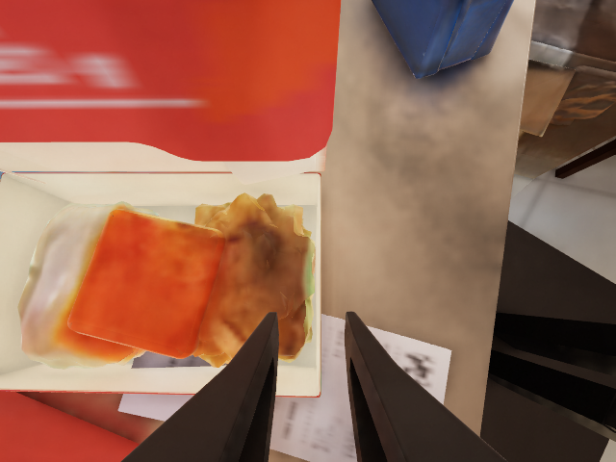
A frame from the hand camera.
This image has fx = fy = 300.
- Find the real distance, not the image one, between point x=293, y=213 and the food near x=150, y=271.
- I'd say 0.077 m.
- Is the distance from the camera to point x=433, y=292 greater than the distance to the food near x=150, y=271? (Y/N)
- Y
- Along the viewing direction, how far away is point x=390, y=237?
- Approximately 0.194 m.
